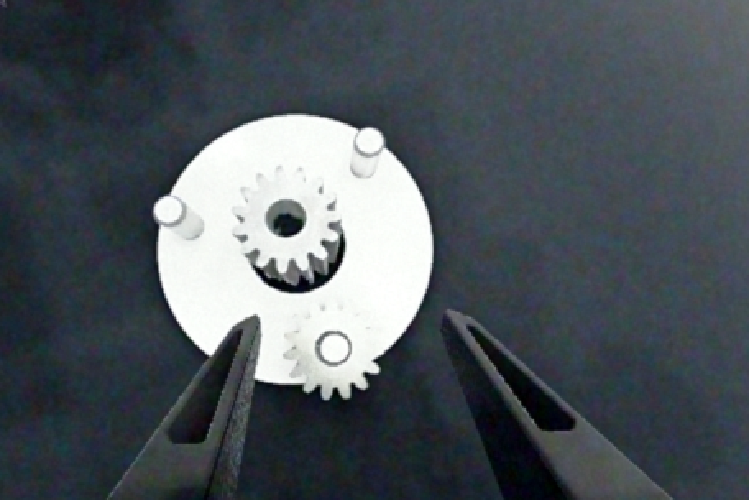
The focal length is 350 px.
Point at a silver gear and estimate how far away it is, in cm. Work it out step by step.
Pixel: (270, 209)
Edge pixels: (252, 263), (323, 181)
Apparent size = √((323 - 252)² + (263 - 181)²) = 108 px
Real size ≈ 4.4 cm
Depth = focal length × real size / apparent size = 350 × 4.4 / 108 = 14.3 cm
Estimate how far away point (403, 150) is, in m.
0.19
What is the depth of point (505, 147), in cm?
19.0
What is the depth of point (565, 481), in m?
0.06
